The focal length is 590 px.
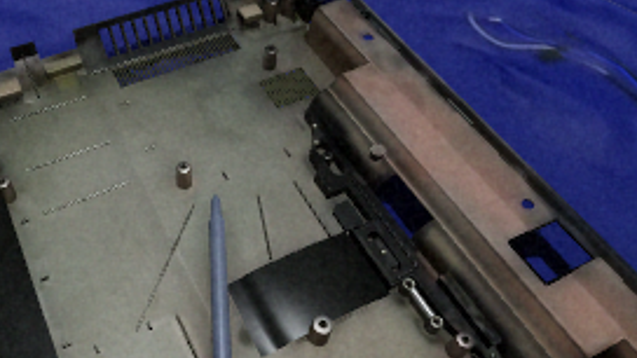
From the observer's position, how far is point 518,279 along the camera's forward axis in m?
0.22

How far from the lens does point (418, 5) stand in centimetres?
33.8

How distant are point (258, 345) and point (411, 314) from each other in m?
0.06

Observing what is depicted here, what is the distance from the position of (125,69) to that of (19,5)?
3.25 inches

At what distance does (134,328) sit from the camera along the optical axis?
0.655ft

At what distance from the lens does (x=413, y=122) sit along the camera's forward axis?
25.2 centimetres

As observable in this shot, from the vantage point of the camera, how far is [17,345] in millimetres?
184

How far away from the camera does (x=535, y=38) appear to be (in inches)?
13.19

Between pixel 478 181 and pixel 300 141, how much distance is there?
0.239 feet

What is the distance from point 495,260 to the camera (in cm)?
22.3

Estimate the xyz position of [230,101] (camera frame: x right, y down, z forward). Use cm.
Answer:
(-4.2, -3.6, 26.9)

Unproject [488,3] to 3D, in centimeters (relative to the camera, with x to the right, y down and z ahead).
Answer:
(8.9, -9.8, 34.8)

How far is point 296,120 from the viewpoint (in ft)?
0.88

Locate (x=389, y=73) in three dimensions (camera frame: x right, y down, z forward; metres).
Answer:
(0.028, -0.046, 0.267)

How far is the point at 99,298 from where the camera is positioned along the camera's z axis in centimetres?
20.3
